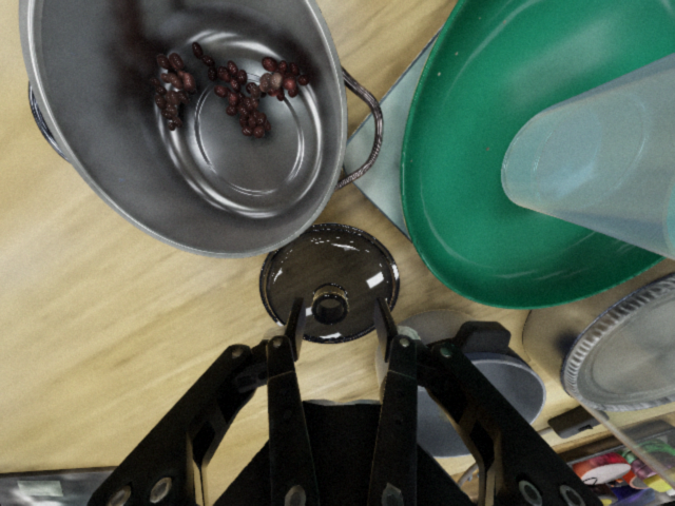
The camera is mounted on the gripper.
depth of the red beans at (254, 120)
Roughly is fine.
12 cm
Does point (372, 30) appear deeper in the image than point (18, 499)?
no
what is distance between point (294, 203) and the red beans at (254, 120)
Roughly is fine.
5 cm
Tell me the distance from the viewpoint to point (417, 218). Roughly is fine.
12 cm
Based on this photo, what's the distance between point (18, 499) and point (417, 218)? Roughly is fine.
68 cm
